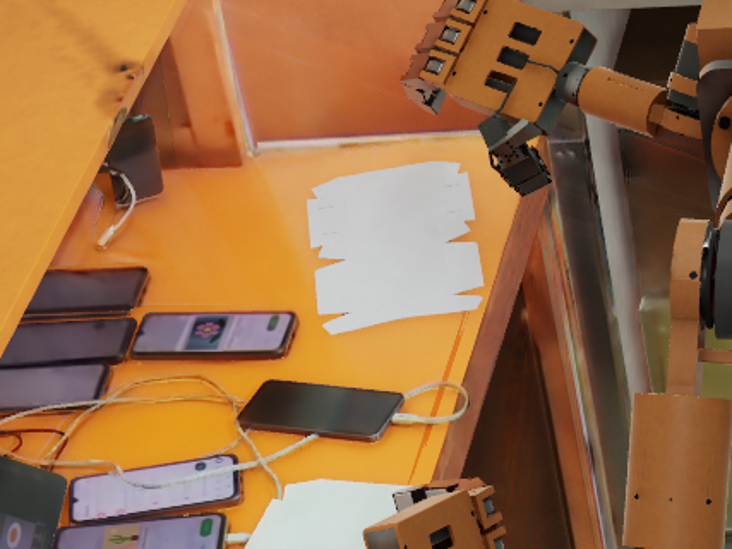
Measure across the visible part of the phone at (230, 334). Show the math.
Actual size ~ 17.1 cm
Endpoints: (135, 336), (291, 334)
Size in pixels = sqrt((291 - 135)**2 + (336 - 334)**2) = 156 px
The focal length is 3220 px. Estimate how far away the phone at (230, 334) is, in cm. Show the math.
Distance = focal length * actual size / size in pixels = 3220 * 17.1 / 156 = 353.0 cm
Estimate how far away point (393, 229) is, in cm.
357.7
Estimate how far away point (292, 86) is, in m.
3.729
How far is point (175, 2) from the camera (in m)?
3.410
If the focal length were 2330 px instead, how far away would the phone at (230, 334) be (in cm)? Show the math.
Distance = focal length * actual size / size in pixels = 2330 * 17.1 / 156 = 255.4 cm
